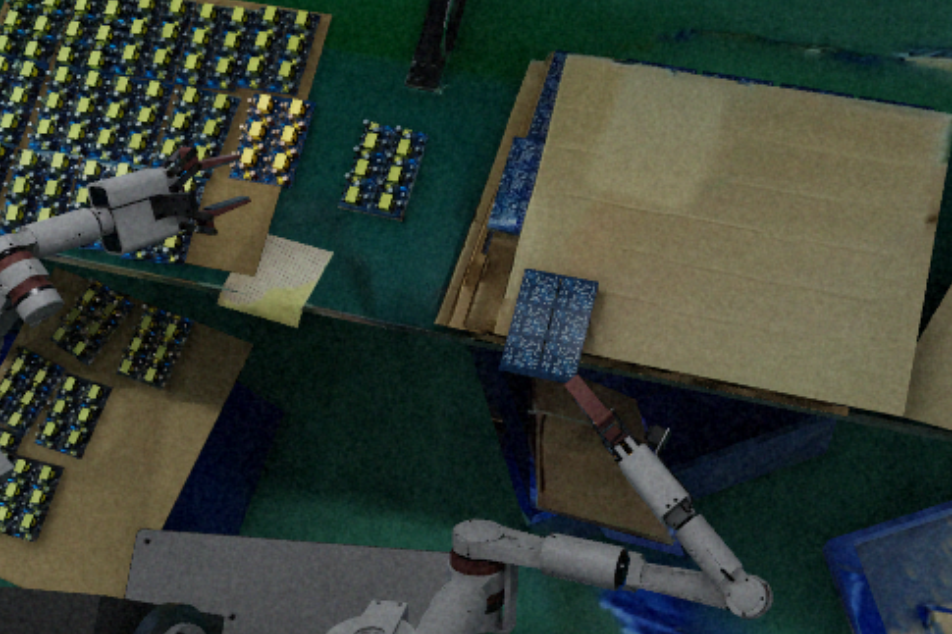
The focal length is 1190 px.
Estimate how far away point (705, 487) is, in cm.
218.7
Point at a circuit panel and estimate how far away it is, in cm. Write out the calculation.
Pixel: (42, 130)
Opposite edges: (54, 151), (80, 72)
Size in pixels = √((80 − 54)² + (151 − 72)²) = 83 px
Actual size ≈ 12.1 cm
Distance from the camera = focal length × actual size / size in pixels = 1190 × 12.1 / 83 = 173.5 cm
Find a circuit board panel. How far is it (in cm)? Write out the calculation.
Pixel: (566, 315)
Opposite edges: (512, 316), (586, 334)
Size in pixels = √((586 − 512)² + (334 − 316)²) = 76 px
Actual size ≈ 9.7 cm
Distance from the camera = focal length × actual size / size in pixels = 1190 × 9.7 / 76 = 151.9 cm
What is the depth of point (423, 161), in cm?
167.8
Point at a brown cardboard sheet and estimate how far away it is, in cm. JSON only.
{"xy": [79, 550], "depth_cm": 202.5}
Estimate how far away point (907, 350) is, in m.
1.440
